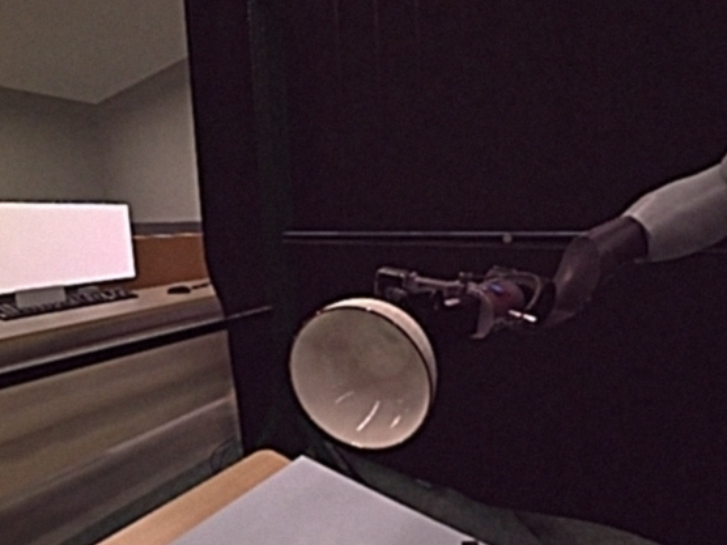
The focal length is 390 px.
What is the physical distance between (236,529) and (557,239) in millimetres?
816

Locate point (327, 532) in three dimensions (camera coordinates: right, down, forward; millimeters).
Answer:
(-44, 329, 503)

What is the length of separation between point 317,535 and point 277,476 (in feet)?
0.459

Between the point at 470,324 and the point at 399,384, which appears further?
the point at 470,324

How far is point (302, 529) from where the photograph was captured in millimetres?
510

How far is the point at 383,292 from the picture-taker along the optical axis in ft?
1.716

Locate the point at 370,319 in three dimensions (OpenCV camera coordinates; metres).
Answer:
(0.007, 0.040, 0.331)

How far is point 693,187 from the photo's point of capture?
1.549 feet

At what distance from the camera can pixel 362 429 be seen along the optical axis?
31.8 cm

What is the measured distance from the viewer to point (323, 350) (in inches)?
13.37

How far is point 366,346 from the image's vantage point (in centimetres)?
34.1

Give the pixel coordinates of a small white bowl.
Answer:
[374,392]

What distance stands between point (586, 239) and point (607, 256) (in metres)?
0.035

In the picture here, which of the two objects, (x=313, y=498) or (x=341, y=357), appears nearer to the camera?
(x=341, y=357)

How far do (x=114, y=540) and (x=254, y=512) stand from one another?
7.23 inches

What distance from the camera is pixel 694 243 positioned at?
0.465m

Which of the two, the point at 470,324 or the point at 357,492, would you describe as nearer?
the point at 470,324

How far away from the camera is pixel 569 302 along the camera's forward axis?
20.53 inches
